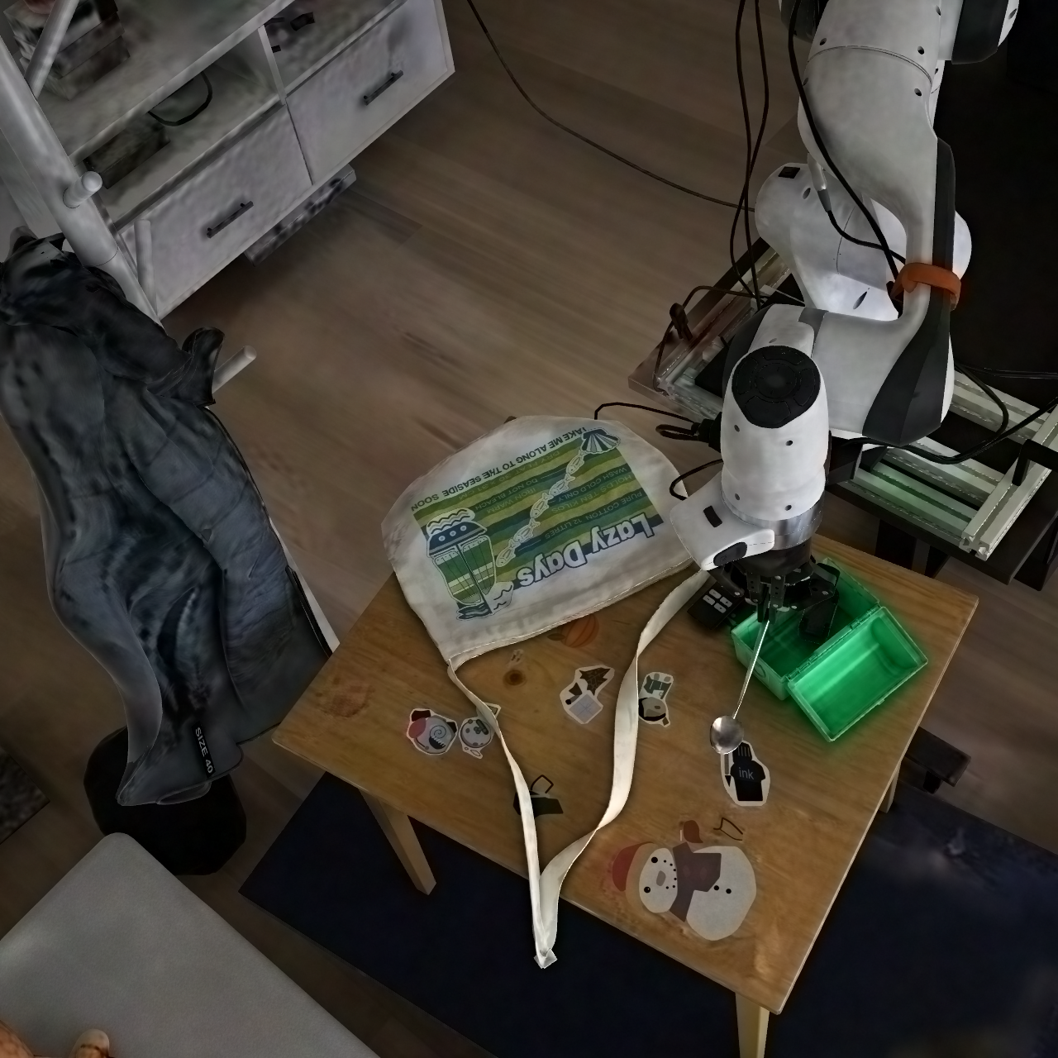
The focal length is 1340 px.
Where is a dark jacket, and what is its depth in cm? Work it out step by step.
Pixel: (187, 517)
Endpoints: (42, 534), (247, 466)
Apparent span = √((247 − 42)² + (534 − 466)²) = 216 px
Real span ≈ 22.6 cm
Depth = focal length × real span / apparent span = 1340 × 22.6 / 216 = 140.2 cm
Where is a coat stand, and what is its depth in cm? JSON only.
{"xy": [55, 193], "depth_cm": 120.7}
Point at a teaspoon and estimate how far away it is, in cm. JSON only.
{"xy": [721, 739], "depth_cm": 127.1}
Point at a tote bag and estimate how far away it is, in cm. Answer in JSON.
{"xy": [534, 495], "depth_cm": 158.3}
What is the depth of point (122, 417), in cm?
130.6
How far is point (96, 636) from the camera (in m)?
1.404
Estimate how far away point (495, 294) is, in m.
3.143
